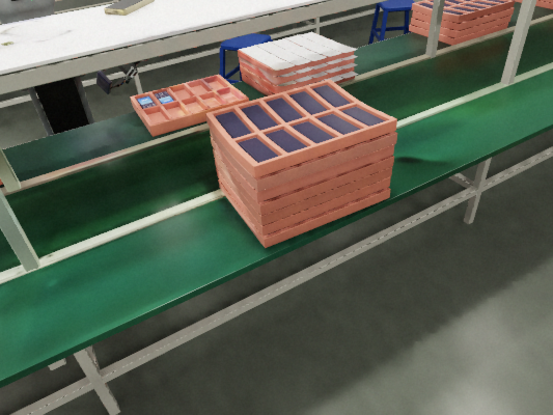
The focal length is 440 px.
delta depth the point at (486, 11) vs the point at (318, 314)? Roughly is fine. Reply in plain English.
My estimate is 0.3 m.
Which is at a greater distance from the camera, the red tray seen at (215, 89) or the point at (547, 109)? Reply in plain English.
The red tray seen at (215, 89) lies farther out.
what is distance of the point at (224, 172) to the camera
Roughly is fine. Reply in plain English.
1.2 m, roughly.
